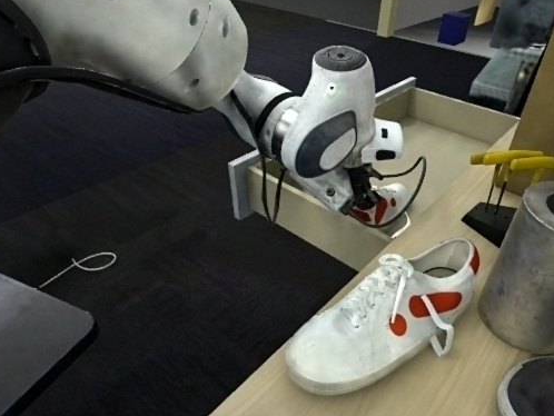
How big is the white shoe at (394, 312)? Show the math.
Real size ≈ 21.8 cm
Opposite edges: (286, 356), (476, 280)
Size in pixels = √((476 - 286)² + (356 - 280)²) = 205 px
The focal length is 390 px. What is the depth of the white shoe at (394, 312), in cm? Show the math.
Distance = focal length × real size / size in pixels = 390 × 21.8 / 205 = 41.5 cm
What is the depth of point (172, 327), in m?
1.453
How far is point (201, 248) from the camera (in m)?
1.793
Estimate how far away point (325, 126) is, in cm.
49.4
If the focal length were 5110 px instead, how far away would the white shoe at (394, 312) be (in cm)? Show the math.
Distance = focal length × real size / size in pixels = 5110 × 21.8 / 205 = 543.4 cm
